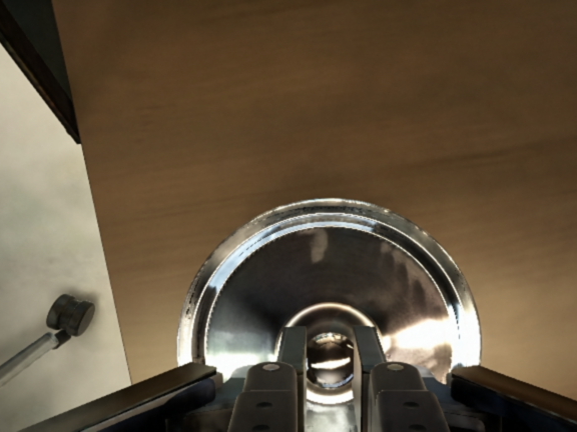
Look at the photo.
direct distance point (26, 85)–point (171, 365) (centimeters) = 84.8
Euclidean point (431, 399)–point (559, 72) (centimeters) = 18.3
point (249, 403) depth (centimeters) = 10.4
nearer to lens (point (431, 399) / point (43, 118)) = point (431, 399)
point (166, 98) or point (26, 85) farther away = point (26, 85)
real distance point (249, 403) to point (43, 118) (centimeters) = 96.4
